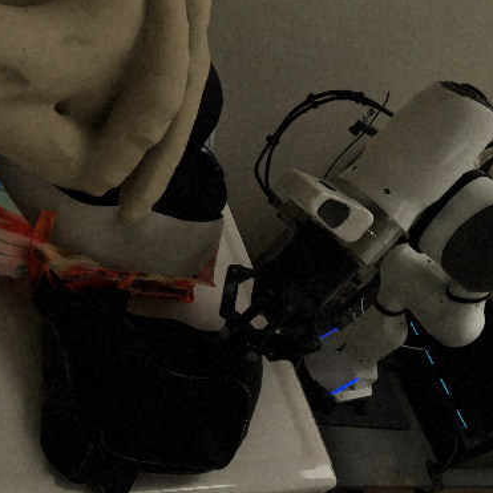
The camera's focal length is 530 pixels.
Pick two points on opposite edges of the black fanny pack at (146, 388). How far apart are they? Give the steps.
Real span ≈ 18.9 cm
Endpoints: (66, 375), (254, 407)
Span in pixels = sqrt((254 - 66)^2 + (407 - 375)^2) = 191 px
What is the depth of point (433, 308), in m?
1.097
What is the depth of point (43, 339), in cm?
54.7
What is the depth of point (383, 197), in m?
0.487
